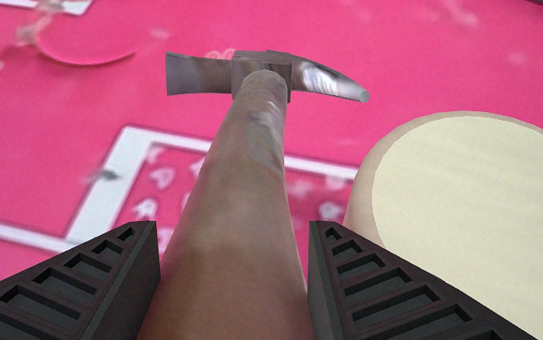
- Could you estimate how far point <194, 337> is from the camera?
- The range from the camera to point <194, 337> is 6.2 centimetres.
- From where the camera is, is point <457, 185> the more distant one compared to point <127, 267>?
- Yes.
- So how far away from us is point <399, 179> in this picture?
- From the look of it, point <399, 179> is 21.2 centimetres from the camera.
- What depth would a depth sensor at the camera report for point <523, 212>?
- The camera is separated from point <523, 212> by 20.3 centimetres.
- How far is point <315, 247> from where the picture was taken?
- The distance from the camera to point <315, 247> is 6.9 centimetres.
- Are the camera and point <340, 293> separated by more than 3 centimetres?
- Yes.
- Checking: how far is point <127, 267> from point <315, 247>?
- The direct distance between point <127, 267> and point <315, 247> works out to 2.7 centimetres.
